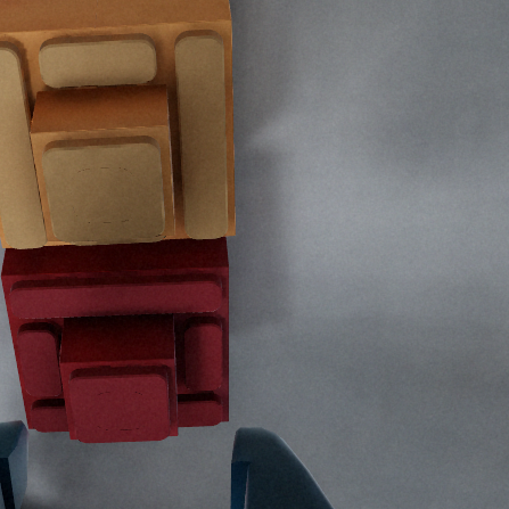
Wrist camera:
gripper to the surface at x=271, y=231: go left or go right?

right

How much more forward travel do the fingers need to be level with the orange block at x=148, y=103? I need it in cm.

1.8 centimeters

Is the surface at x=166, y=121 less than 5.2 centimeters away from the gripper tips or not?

yes

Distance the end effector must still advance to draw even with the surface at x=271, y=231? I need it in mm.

42 millimeters

